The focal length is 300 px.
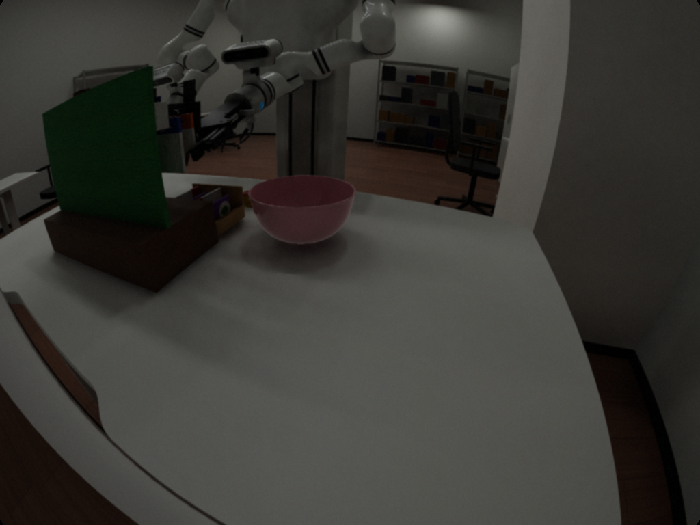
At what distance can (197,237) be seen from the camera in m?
0.363

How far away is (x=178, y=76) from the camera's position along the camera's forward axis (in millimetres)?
473

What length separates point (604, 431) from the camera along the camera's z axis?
16.3 centimetres

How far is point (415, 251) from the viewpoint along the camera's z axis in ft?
1.379

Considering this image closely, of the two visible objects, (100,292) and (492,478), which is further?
(100,292)

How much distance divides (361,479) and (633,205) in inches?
53.16

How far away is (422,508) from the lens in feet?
0.453

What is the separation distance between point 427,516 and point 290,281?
0.274 m

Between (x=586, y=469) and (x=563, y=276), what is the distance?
1.177m

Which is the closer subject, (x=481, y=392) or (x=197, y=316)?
(x=481, y=392)

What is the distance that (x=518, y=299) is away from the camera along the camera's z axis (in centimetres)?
33.0

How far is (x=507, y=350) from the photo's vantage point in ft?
0.845

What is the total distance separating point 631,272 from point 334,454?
147.1cm

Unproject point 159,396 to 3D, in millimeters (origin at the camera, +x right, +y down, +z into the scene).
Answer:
(-154, 108, 192)

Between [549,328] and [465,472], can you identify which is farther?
[549,328]

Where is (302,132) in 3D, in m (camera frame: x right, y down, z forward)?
(-0.143, -0.392, 0.836)

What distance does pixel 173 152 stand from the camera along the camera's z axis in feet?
0.998

